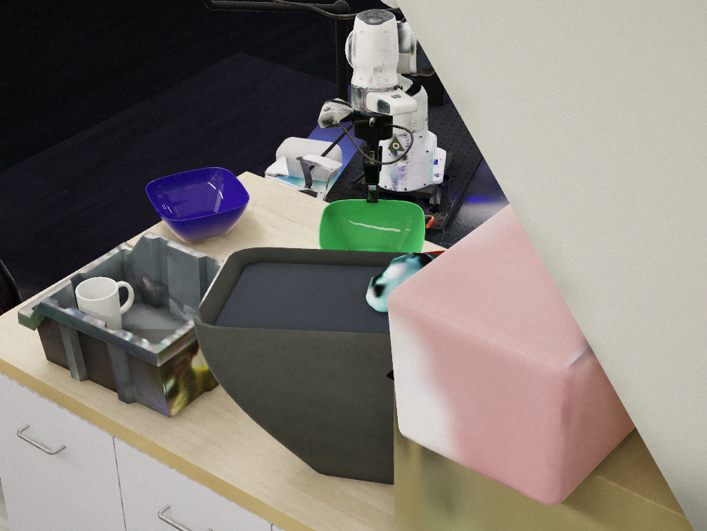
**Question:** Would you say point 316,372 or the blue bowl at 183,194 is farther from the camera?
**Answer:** The blue bowl at 183,194.

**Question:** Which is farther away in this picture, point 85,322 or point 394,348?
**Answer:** Point 85,322.

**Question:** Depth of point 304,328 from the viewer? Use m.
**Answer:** 2.29m.

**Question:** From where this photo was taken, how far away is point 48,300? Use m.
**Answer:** 2.57m.

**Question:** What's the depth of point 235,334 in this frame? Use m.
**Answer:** 2.26m.

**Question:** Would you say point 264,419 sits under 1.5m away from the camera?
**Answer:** No.

